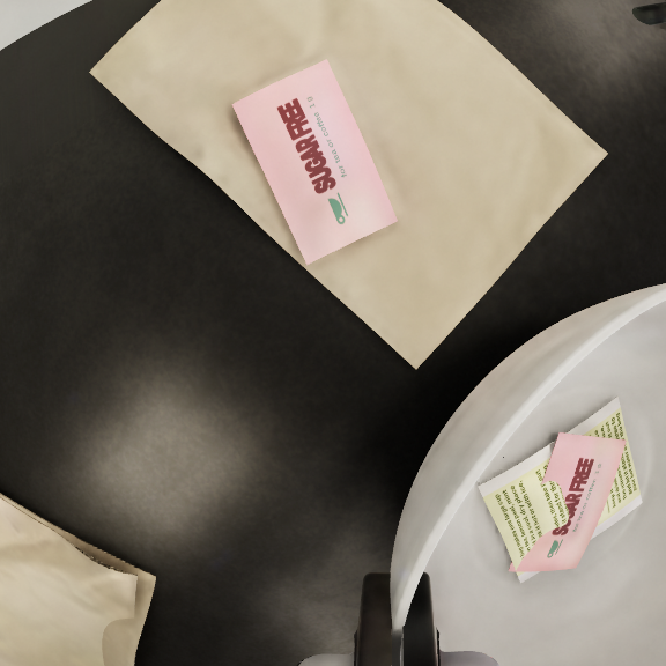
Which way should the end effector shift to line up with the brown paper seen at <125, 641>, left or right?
Left, I think.
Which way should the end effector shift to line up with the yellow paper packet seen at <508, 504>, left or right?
Right, I think.
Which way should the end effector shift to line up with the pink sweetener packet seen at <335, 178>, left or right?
Left, I think.
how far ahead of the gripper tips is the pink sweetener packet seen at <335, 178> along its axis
4.3 centimetres ahead.
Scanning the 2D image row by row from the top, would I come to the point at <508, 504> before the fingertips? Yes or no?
Yes.
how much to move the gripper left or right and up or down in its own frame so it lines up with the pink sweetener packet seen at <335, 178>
It's 1.8 centimetres to the left and 11.4 centimetres up in the gripper's frame.
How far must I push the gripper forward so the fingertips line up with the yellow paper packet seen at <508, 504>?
4.5 centimetres ahead.
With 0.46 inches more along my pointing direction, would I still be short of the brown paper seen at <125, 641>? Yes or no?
yes
